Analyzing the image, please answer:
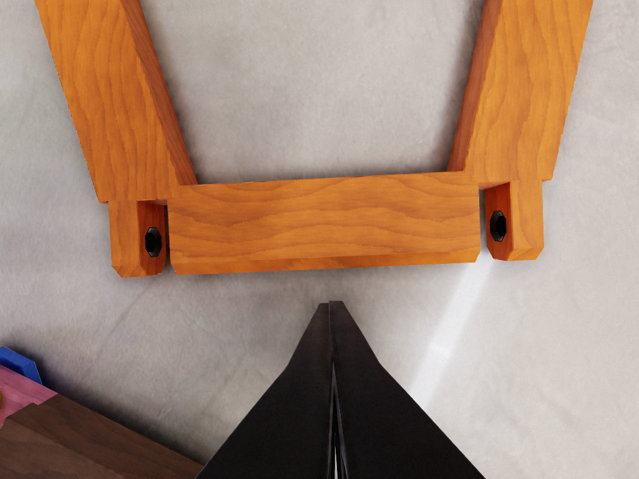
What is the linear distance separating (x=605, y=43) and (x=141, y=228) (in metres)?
0.17

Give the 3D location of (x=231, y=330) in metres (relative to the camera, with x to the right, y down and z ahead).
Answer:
(-0.032, 0.033, 0.114)

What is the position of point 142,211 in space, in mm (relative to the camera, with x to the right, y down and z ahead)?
(-56, -9, 101)

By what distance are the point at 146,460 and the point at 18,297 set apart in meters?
0.08

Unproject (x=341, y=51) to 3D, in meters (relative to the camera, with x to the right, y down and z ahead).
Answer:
(0.008, -0.066, 0.112)

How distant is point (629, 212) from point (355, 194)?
3.83 inches

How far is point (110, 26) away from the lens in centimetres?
9.8

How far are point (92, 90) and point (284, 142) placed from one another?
61mm

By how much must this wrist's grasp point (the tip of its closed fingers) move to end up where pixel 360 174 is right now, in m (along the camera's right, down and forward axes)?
(0.010, -0.047, 0.016)

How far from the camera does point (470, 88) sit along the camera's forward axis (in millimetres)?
104

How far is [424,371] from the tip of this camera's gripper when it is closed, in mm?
43

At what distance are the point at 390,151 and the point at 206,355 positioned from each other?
9.9 centimetres

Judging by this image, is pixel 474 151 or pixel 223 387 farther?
pixel 223 387

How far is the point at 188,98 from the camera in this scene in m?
0.11

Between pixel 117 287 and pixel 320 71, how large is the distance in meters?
0.11

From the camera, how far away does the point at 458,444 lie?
4.43 inches

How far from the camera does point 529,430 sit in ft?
0.37

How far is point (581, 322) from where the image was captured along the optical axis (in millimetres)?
110

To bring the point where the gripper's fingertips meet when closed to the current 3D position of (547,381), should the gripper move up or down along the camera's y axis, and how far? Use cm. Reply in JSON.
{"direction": "down", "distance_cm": 2.6}

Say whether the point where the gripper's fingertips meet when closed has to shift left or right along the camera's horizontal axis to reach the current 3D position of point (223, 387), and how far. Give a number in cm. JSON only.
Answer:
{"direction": "left", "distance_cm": 3.9}

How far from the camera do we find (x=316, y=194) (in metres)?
0.10

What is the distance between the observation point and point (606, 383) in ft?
0.36

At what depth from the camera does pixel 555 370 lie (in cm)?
11.1
